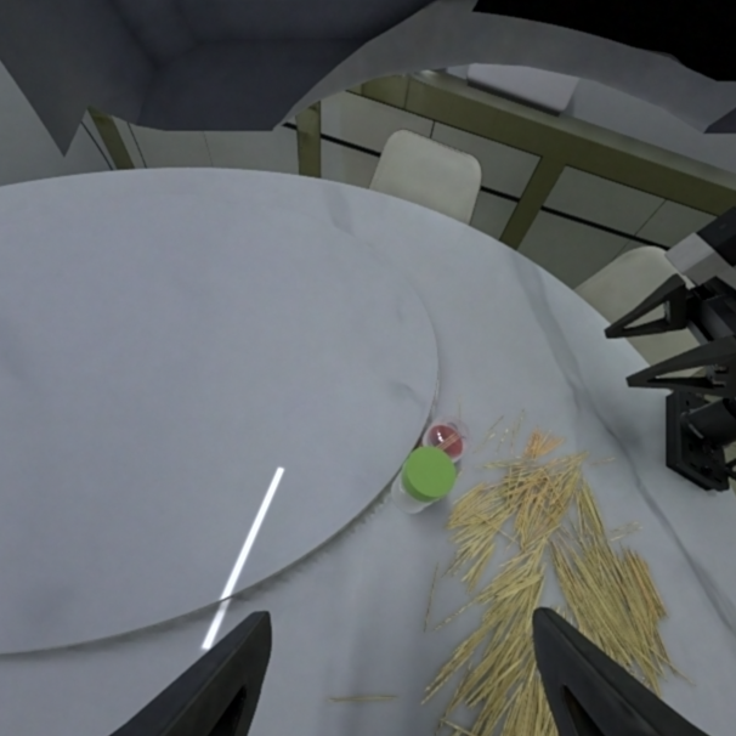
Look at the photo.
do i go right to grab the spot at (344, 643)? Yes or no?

no

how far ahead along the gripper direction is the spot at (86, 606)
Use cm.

10.5 cm

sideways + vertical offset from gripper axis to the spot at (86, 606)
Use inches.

9.0 in to the left, then 4.3 in down

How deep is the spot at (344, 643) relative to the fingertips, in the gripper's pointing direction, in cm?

13.2 cm

